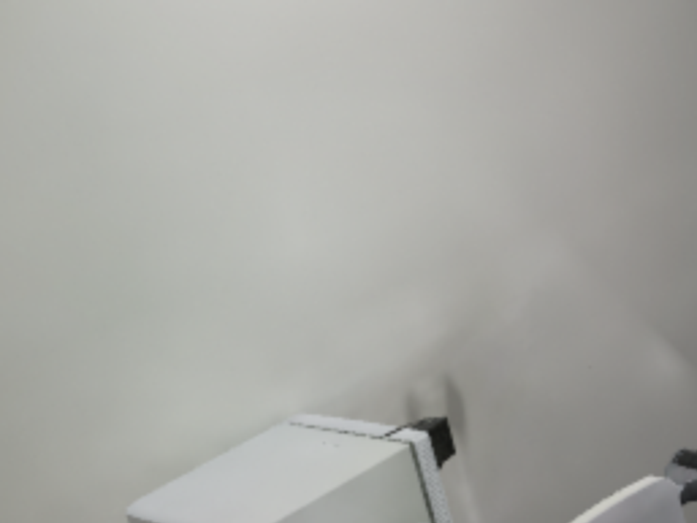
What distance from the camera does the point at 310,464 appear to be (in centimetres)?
226.1

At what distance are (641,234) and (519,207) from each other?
28.8 cm

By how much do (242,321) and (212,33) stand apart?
19.07 inches

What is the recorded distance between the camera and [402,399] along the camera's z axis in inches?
103.49

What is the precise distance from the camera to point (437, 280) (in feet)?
8.65

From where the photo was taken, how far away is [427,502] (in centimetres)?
227.0

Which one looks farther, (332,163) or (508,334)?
(508,334)

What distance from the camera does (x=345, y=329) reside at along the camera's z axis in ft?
8.40

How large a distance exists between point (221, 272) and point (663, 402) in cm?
99.8

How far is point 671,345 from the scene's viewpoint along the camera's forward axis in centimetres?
289.7

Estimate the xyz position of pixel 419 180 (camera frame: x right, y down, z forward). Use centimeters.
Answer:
(12.5, -14.4, 259.9)

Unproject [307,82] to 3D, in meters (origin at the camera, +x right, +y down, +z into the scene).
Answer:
(-0.070, -0.304, 2.481)

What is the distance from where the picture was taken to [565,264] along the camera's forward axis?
108.73 inches

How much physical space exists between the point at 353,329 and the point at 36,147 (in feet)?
2.15

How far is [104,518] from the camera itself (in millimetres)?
2387

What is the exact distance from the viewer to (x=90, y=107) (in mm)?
2311

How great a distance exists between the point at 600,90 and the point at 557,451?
2.266 ft

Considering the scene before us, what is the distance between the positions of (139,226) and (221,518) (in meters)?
0.52

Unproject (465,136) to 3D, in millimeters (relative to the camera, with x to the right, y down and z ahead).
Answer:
(209, -224, 2634)
